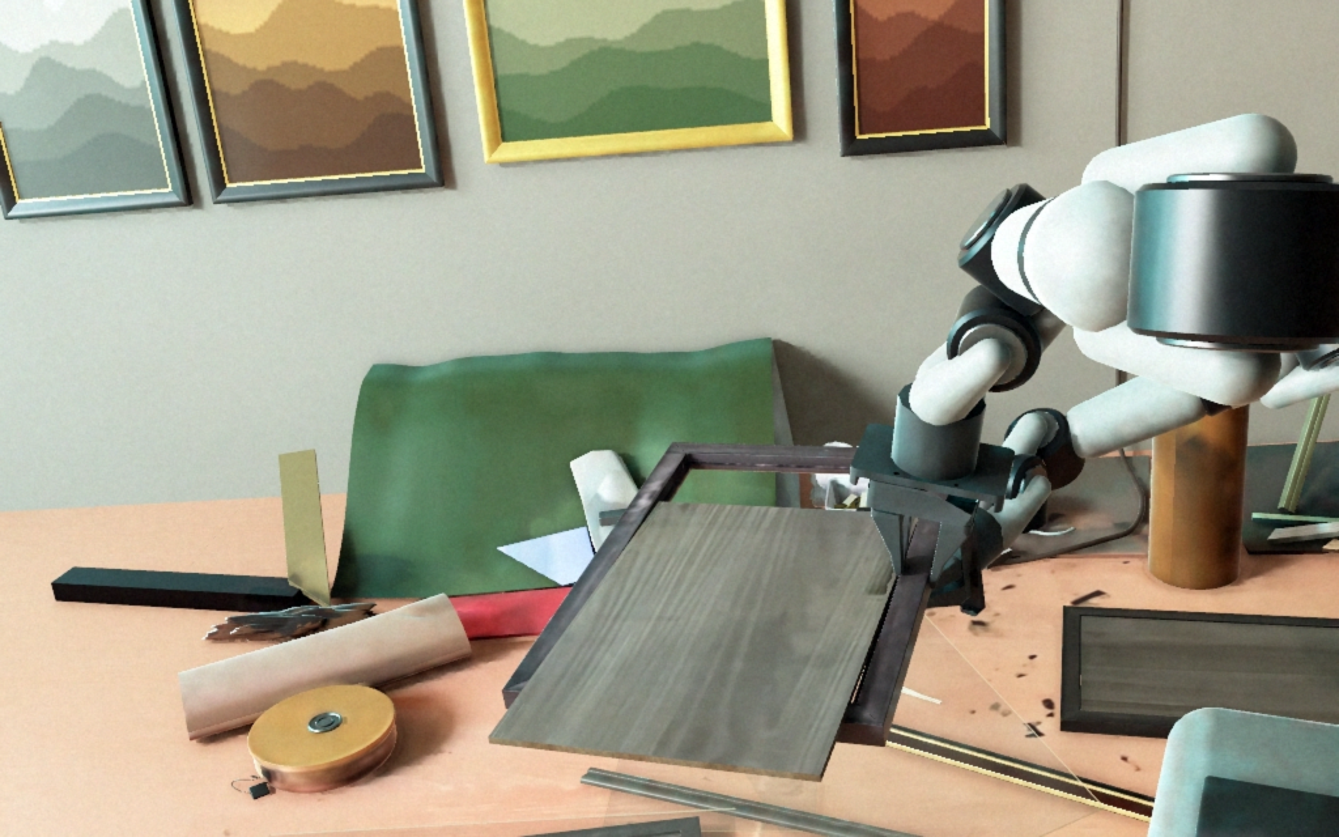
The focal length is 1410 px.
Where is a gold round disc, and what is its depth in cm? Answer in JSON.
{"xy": [309, 736], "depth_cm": 158.9}
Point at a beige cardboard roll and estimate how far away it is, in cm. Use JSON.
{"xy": [436, 644], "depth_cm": 177.1}
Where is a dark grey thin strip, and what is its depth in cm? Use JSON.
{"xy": [704, 799], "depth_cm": 146.7}
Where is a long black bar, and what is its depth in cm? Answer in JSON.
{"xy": [145, 590], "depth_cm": 201.2}
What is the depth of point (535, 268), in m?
2.188
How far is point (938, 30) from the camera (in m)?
2.011
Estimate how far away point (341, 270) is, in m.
2.212
